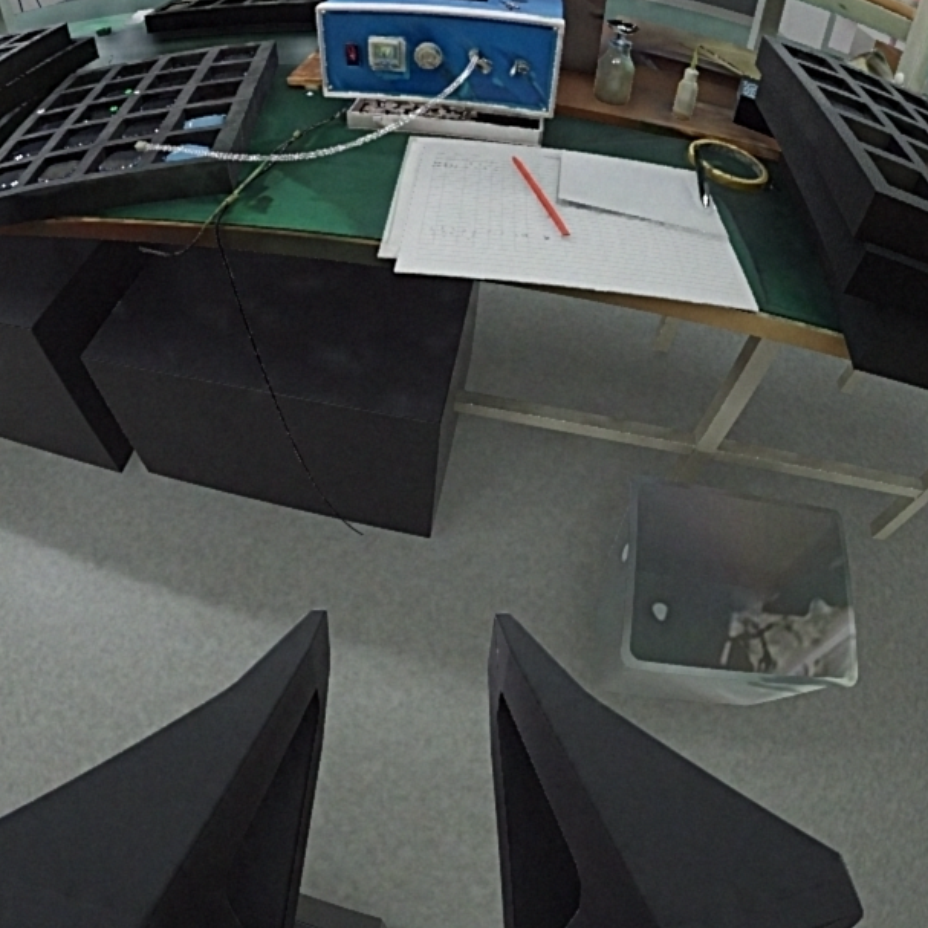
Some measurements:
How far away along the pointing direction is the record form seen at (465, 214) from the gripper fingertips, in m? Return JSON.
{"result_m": 0.433}
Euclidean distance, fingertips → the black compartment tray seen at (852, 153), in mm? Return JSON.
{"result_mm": 425}
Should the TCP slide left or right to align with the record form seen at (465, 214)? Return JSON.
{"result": "right"}
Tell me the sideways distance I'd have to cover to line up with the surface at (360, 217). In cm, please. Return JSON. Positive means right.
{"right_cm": -4.6}
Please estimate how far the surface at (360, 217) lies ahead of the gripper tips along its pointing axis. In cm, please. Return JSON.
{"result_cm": 43.4}
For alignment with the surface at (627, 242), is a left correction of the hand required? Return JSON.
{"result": false}
